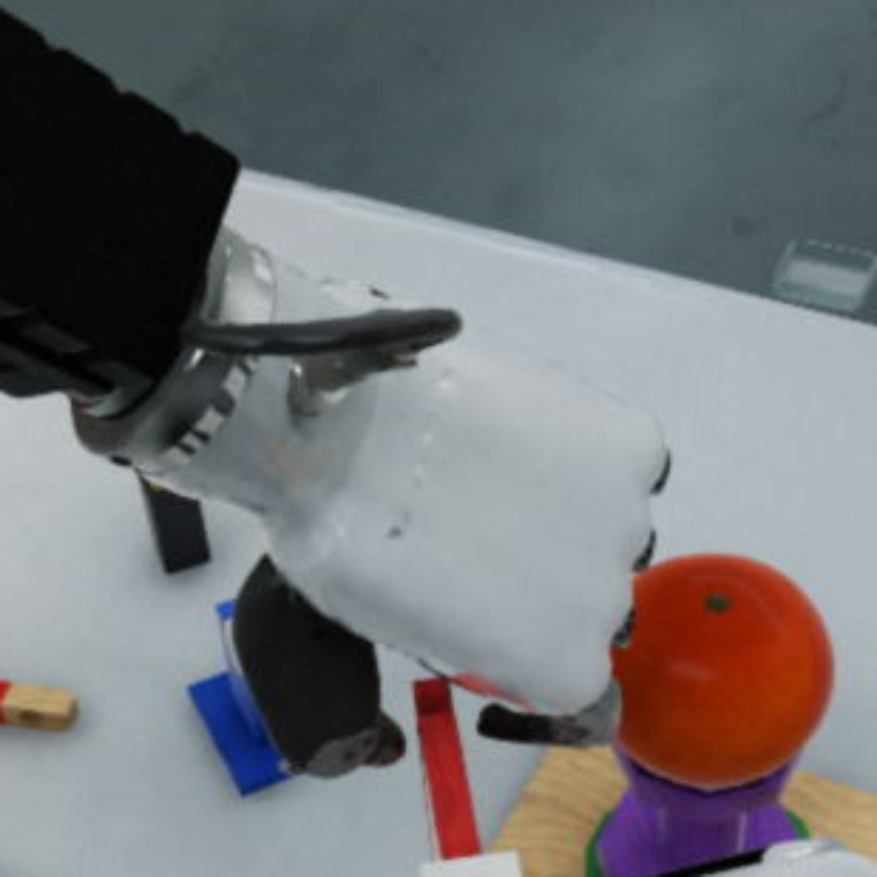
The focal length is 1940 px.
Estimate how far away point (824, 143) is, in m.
2.188
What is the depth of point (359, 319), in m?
0.345
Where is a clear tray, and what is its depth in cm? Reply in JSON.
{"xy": [813, 262], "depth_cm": 202.9}
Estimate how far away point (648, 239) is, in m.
2.082
